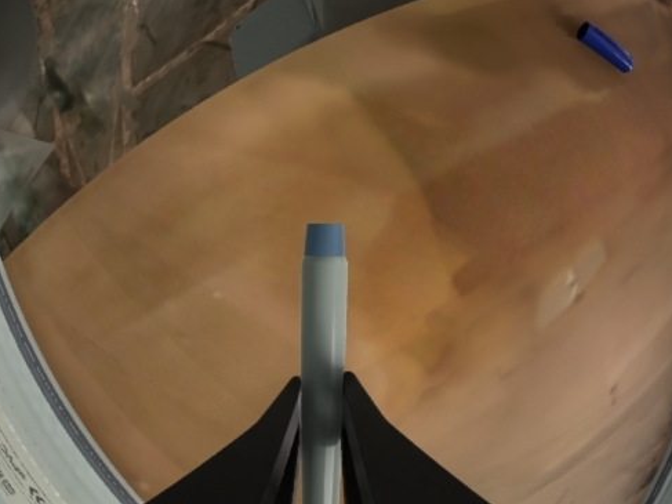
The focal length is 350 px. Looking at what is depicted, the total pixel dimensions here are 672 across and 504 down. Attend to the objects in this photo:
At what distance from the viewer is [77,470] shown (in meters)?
0.14

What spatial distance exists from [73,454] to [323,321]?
191 mm

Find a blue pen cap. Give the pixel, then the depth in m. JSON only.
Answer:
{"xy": [596, 35], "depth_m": 0.142}

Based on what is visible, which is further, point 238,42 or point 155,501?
point 238,42

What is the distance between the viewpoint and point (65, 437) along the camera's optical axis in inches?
5.74

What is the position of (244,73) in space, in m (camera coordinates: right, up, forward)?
(-0.213, 0.419, 0.740)

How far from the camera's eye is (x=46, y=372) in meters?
0.15

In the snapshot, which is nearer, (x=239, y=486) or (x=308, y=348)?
(x=239, y=486)

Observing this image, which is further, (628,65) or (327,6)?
(327,6)

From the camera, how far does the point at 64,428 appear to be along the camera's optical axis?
14.6 centimetres

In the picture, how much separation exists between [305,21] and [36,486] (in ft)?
2.68

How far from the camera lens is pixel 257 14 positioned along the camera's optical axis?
694 mm

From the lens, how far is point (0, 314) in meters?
0.14

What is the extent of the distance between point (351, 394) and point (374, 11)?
1.160 ft

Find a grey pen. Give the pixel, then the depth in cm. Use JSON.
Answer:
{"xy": [315, 489], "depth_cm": 9.8}

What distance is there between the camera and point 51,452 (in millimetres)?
136

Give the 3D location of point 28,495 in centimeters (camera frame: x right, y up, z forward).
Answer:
(-18.5, -15.1, 11.9)

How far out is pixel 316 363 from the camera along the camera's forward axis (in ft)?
0.32

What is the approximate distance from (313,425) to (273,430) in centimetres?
3.1
